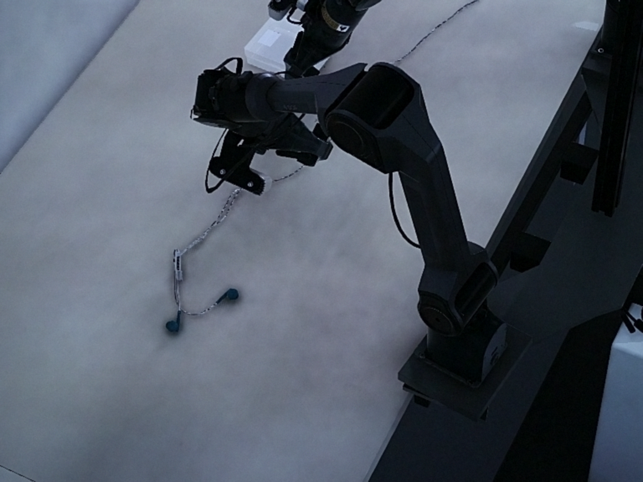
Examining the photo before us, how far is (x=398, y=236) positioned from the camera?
1986 mm

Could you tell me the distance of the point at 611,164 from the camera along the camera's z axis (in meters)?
1.892

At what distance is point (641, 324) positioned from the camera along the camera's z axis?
6.142ft

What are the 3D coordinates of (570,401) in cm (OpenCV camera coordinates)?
(40.0, 25.7, 230.3)

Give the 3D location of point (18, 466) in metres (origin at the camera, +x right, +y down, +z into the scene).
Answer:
(-0.381, 0.284, 1.806)

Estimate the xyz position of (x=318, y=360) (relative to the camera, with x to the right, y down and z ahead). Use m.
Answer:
(-0.004, 0.156, 1.872)

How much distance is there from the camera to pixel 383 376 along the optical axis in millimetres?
1851

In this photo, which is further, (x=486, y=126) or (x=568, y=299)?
(x=486, y=126)

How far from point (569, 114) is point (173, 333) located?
1192mm

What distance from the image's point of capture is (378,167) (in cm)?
155.4

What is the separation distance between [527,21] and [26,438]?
3.262 ft

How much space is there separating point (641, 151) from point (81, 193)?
80.2 cm

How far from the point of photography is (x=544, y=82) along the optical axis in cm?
214.2

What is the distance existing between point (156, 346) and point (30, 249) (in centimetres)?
25.5

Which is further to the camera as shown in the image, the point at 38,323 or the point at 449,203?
the point at 38,323

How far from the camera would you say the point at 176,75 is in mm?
2200

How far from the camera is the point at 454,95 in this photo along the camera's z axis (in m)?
2.138

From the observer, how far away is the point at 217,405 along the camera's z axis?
184.1cm

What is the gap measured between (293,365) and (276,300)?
0.347 feet

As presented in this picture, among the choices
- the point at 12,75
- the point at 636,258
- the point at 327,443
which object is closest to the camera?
the point at 327,443

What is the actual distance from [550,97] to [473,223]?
0.262 m

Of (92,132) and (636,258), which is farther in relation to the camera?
(92,132)

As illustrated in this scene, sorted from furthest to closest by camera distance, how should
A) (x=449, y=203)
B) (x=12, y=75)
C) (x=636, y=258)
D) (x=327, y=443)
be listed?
(x=12, y=75) → (x=636, y=258) → (x=327, y=443) → (x=449, y=203)
